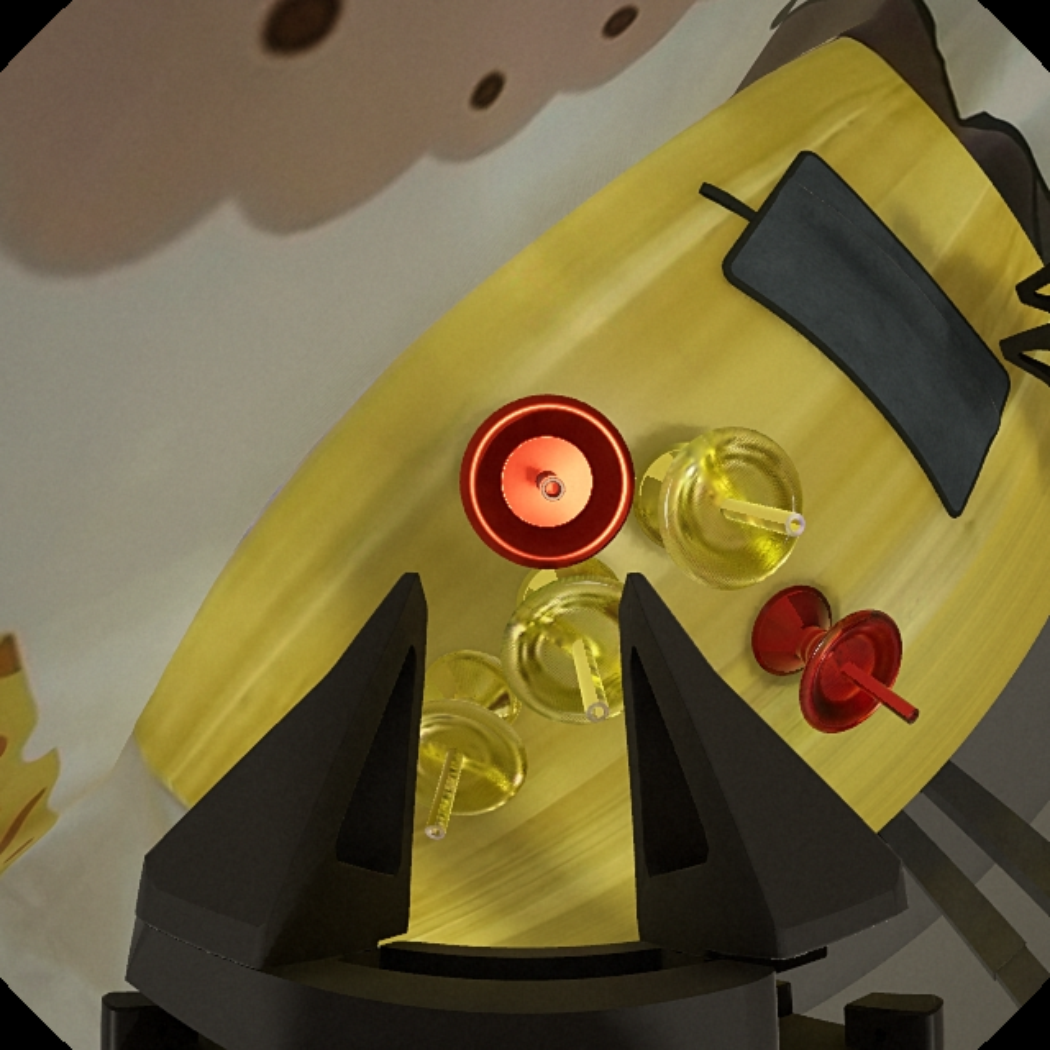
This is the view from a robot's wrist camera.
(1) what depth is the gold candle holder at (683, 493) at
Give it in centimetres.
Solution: Approximately 19.9 cm.
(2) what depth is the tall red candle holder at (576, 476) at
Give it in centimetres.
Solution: Approximately 20.2 cm.
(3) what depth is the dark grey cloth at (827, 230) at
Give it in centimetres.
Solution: Approximately 23.4 cm.
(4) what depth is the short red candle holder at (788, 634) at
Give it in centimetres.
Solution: Approximately 26.1 cm.
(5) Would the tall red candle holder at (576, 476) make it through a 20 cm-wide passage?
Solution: Yes.
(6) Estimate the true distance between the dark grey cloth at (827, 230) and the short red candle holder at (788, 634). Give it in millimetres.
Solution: It's about 271 mm.
